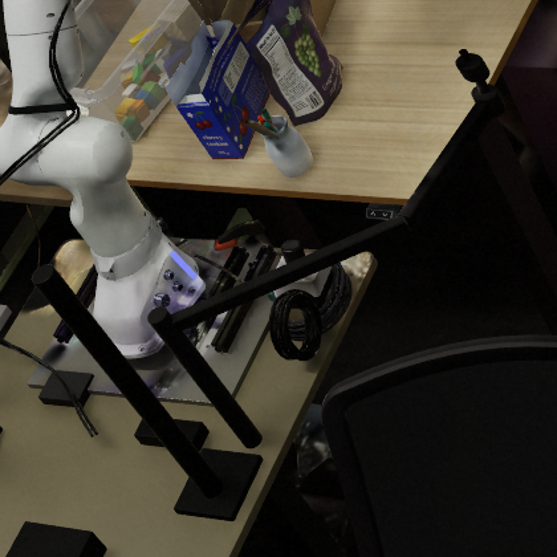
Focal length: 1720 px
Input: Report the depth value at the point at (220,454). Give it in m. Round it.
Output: 2.7
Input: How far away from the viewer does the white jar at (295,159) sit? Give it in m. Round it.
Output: 2.9
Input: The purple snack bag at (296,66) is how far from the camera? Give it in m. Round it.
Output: 3.0
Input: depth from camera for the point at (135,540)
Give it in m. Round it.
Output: 2.6
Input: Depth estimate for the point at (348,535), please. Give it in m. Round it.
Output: 3.5
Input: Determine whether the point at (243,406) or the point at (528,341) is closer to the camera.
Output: point at (528,341)
